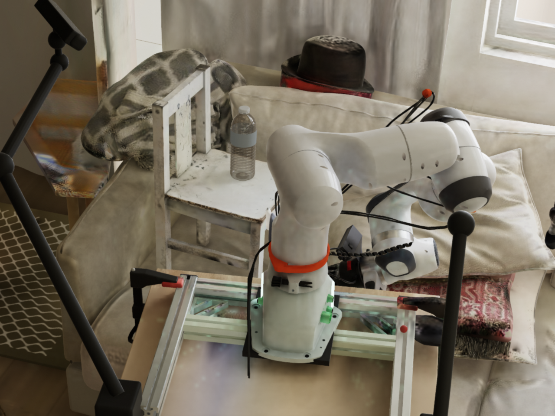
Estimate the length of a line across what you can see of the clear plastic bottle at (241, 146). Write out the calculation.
Physical size ~ 6.3 cm
Edges: (230, 146), (255, 146)
Size in the image = 255 - 230 = 25 px
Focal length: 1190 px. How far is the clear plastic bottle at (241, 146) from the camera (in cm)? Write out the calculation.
Depth = focal length * physical size / size in the image = 1190 * 6.3 / 25 = 299.9 cm
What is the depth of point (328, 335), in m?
2.345
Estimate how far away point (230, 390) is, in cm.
228.3
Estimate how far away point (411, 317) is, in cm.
241.2
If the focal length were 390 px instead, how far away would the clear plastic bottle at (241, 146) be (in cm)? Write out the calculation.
Depth = focal length * physical size / size in the image = 390 * 6.3 / 25 = 98.3 cm
